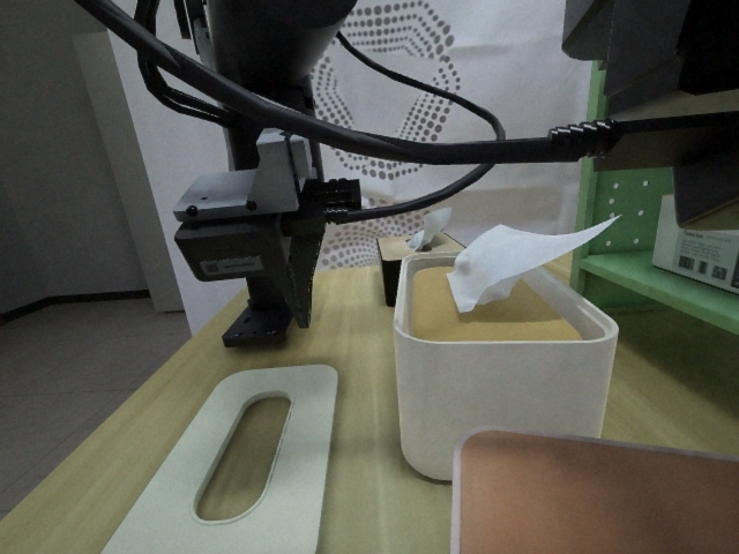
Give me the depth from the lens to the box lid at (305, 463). Roughly 19.7 cm
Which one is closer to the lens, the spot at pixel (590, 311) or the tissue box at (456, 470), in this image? The tissue box at (456, 470)
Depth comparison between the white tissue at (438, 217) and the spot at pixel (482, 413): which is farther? The white tissue at (438, 217)
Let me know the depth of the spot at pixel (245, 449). Roughly 21.7 cm
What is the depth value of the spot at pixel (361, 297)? Roughly 47.1 cm
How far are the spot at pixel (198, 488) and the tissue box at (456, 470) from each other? Roughly 16.8 cm
